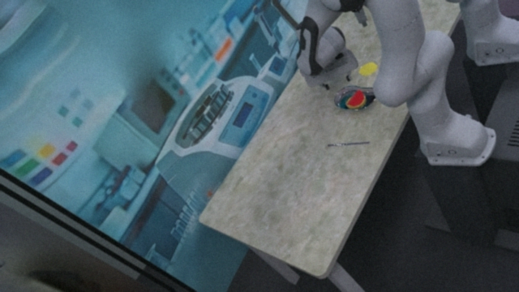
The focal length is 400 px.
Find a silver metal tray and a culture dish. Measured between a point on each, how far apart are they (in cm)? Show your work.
Silver metal tray: pixel (367, 93), depth ≈ 166.5 cm
Culture dish: pixel (371, 66), depth ≈ 176.1 cm
Gap across the image ≈ 13.9 cm
Depth gap = 176.1 - 166.5 = 9.6 cm
Distance = √(gap across the image² + depth gap²) = √(13.9² + 9.6²) = 16.9 cm
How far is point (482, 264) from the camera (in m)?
1.72
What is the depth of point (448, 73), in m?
2.49
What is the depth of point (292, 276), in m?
2.11
